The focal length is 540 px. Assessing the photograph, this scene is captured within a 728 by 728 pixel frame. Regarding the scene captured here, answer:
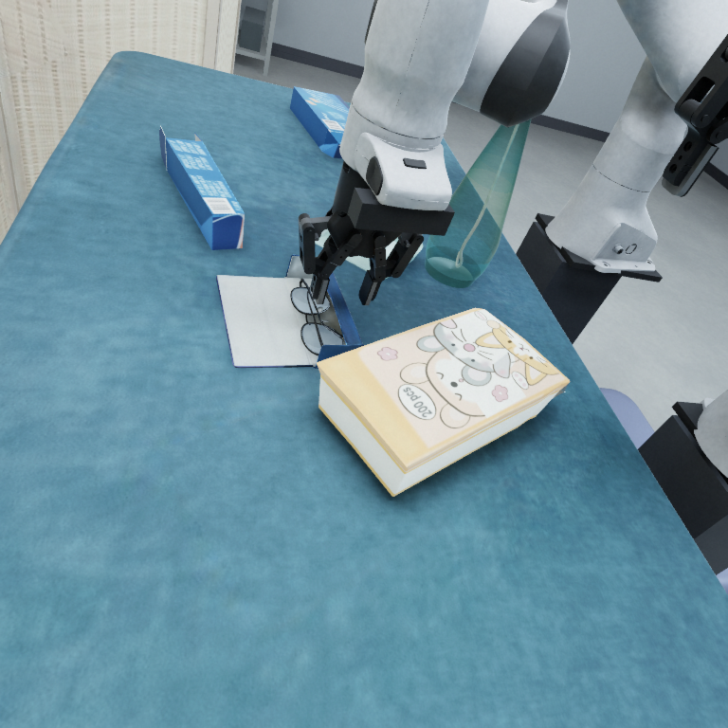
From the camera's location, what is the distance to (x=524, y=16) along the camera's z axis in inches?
18.59

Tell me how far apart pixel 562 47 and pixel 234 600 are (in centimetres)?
53.2

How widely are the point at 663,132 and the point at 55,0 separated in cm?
114.1

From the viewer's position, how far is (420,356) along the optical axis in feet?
1.787

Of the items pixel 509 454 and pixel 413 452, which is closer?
pixel 413 452

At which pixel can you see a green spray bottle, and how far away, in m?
(480,210), 0.726 m

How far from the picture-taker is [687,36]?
0.744 m

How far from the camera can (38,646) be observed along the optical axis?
346mm

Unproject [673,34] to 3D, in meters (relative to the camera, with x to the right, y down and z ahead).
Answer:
(0.431, -0.459, 0.756)

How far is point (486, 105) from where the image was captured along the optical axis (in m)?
0.511

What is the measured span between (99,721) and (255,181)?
743 mm

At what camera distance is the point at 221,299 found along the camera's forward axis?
63.5 centimetres

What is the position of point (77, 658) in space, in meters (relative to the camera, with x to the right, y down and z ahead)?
(-0.183, 0.188, 0.347)

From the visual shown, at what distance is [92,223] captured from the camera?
2.211ft

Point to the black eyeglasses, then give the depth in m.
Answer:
(313,344), 0.621 m

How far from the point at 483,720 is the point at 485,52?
0.536 metres

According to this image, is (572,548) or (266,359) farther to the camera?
(266,359)

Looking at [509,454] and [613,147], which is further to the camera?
[613,147]

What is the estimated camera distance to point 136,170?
79.3cm
